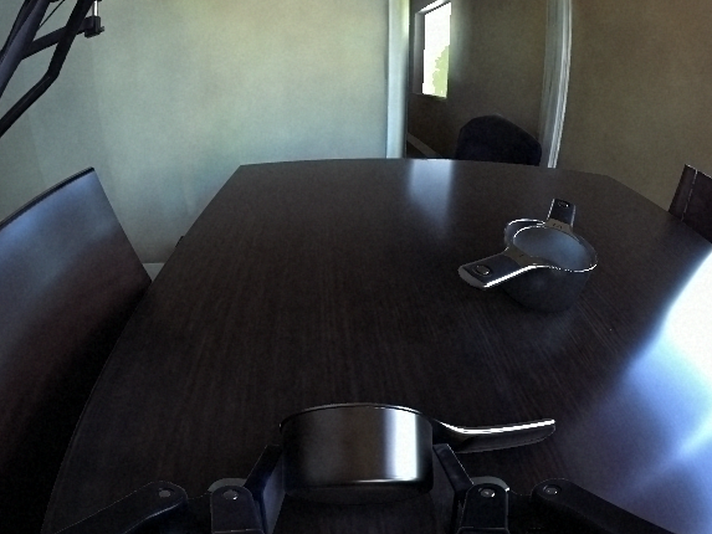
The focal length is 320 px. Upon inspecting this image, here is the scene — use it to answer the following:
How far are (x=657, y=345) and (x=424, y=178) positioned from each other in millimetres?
407

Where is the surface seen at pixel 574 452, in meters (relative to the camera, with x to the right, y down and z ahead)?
(0.122, 0.104, 0.128)

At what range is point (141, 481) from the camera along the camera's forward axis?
0.11 m

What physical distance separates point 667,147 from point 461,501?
4.585 feet

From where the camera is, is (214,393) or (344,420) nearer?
(344,420)

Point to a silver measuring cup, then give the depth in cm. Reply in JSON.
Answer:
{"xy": [326, 460], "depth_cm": 8.9}

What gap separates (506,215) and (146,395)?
0.42 m

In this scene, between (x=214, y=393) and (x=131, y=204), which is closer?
(x=214, y=393)

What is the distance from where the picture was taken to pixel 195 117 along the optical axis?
1093 mm

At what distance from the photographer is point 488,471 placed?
0.13 meters

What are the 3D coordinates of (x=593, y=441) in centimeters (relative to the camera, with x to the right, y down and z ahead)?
(13.8, 10.2, 13.1)

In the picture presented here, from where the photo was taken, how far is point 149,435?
138mm

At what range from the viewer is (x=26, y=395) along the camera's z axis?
13.0 cm

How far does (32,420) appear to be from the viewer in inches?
5.04

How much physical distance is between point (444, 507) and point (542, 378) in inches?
5.09

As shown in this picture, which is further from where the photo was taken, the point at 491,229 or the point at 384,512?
the point at 491,229

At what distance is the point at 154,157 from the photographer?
1.15 metres

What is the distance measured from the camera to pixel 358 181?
0.47 meters
